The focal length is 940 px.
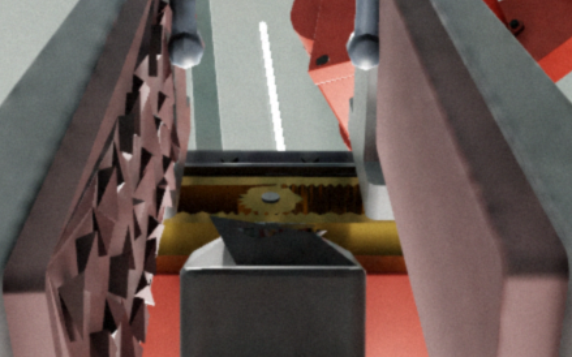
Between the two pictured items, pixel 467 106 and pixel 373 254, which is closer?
pixel 467 106

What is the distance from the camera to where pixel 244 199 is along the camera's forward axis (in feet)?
0.506

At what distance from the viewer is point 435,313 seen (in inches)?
2.49

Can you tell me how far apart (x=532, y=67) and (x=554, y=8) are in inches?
13.59

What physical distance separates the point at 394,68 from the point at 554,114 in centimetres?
2.7

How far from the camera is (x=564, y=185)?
4.8 centimetres

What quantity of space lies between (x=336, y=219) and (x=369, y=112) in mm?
18

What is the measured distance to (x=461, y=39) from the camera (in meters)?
0.069

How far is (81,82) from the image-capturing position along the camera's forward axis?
0.063 meters

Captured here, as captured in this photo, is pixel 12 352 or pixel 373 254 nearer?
pixel 12 352

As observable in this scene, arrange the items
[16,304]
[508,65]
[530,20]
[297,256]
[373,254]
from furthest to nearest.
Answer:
[530,20], [373,254], [297,256], [508,65], [16,304]

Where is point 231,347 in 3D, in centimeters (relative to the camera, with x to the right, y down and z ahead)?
(-0.7, 2.1, 11.8)

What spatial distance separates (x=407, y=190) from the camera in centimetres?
7.6

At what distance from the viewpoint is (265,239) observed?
12.3 centimetres

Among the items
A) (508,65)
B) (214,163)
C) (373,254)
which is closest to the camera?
(508,65)

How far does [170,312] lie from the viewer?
0.149 m

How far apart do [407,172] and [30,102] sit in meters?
0.031

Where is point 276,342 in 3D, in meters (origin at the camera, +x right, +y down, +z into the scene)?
(-0.001, 0.021, 0.118)

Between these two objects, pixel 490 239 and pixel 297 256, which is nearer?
pixel 490 239

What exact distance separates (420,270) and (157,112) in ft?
0.093

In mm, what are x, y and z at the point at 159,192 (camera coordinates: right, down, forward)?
(-11, 1, 82)

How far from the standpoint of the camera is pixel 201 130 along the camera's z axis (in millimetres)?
1306
